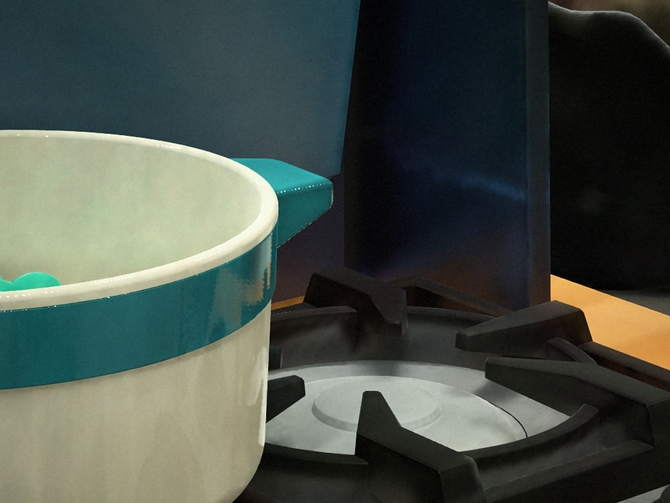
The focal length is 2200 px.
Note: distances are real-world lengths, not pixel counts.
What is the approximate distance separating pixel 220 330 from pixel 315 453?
8.7 cm

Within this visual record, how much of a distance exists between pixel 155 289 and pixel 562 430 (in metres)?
0.143

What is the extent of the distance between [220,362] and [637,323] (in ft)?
0.902

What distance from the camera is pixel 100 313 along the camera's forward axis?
39.8 cm

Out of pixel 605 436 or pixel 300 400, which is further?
pixel 300 400

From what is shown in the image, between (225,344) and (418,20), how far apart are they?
0.253 metres

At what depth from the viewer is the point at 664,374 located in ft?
1.835

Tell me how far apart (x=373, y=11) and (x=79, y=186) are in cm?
19.2

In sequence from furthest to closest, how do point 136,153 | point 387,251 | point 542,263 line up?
point 387,251
point 542,263
point 136,153

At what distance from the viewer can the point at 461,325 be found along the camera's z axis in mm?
592

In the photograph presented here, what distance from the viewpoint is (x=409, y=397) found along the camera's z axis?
1.829 ft

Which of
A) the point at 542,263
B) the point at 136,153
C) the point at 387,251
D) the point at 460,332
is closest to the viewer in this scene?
the point at 136,153

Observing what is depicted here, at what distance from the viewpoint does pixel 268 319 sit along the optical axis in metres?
0.449

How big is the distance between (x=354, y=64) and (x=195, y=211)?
0.675 ft

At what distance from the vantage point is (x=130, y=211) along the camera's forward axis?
1.644 feet

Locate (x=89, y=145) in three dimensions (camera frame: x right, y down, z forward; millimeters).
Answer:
(-56, -24, 501)

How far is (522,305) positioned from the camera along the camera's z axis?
2.114 ft

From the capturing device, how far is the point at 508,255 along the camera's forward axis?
2.116 ft

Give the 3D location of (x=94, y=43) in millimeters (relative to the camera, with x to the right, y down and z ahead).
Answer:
(-63, -55, 579)

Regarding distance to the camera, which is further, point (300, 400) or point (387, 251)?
point (387, 251)

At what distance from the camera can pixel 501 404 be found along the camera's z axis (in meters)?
0.578

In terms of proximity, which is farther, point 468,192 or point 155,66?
point 468,192

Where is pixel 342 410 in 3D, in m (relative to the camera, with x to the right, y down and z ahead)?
(0.002, 0.040, 0.548)
